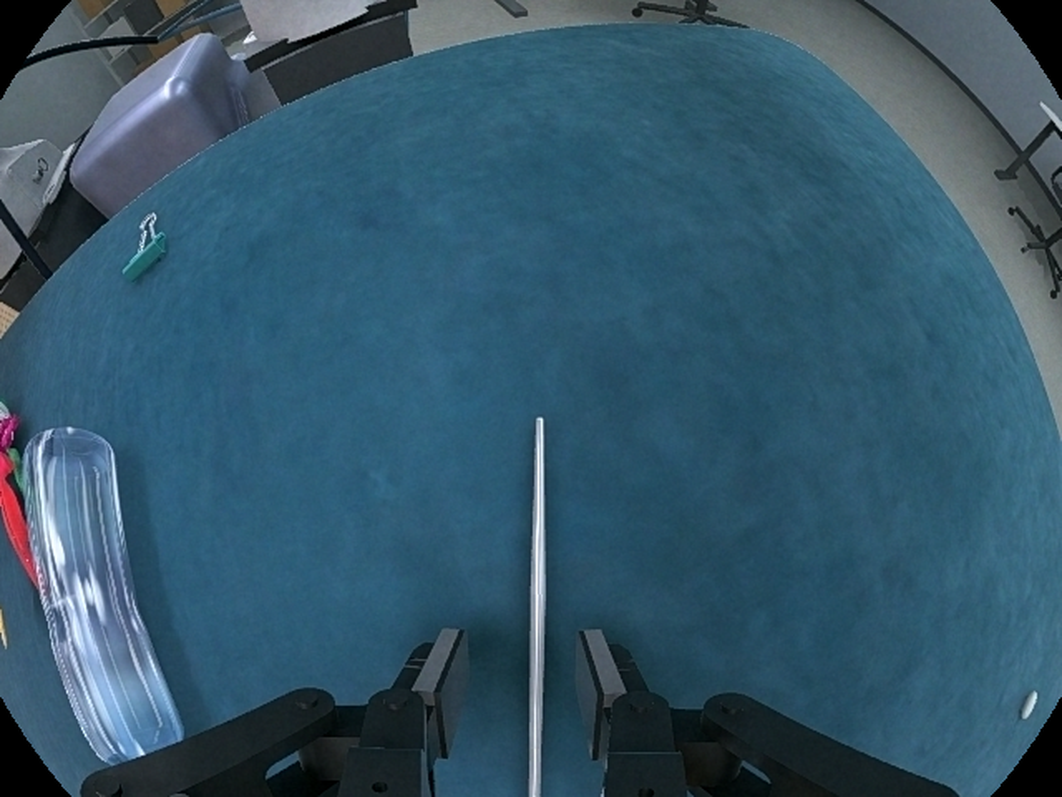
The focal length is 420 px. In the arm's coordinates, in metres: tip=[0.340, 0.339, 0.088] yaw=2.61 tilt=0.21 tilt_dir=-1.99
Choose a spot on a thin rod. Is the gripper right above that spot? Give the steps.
Thin rod: at (535, 751)
Spot straight below the gripper: (524, 648)
Offset right in the image ≈ 0.004 m
Offset up in the image ≈ -0.040 m
Image right, in the arm's axes = (cos(yaw), sin(yaw)) = (cos(2.61), sin(2.61)) = (-0.862, 0.507)
Image up, in the arm's axes = (-sin(yaw), cos(yaw)) = (-0.507, -0.862)
Move = offset right × image right + offset up × image up = 0.004 × (-0.862, 0.507) + (-0.040) × (-0.507, -0.862) = (0.017, 0.037) m
Target = tip + move = (0.340, 0.339) + (0.017, 0.037) = (0.357, 0.376) m
Length of the move = √(0.017² + 0.037²) = 0.041 m
Lined up (within 0.02 m)? 0.041 ≥ 0.02, so no
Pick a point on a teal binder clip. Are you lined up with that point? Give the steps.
Teal binder clip: at (136, 263)
Spot straight below the gripper: (524, 648)
Offset right in the image ≈ -0.241 m
Offset up in the image ≈ 0.173 m
Image right, in the arm's axes = (cos(yaw), sin(yaw)) = (cos(2.61), sin(2.61)) = (-0.862, 0.507)
Image up, in the arm's axes = (-sin(yaw), cos(yaw)) = (-0.507, -0.862)
Move = offset right × image right + offset up × image up = -0.241 × (-0.862, 0.507) + 0.173 × (-0.507, -0.862) = (0.120, -0.271) m
Target = tip + move = (0.340, 0.339) + (0.120, -0.271) = (0.460, 0.068) m
Length of the move = √(0.120² + (-0.271)²) = 0.296 m
Lined up (within 0.02 m)? 0.296 ≥ 0.02, so no
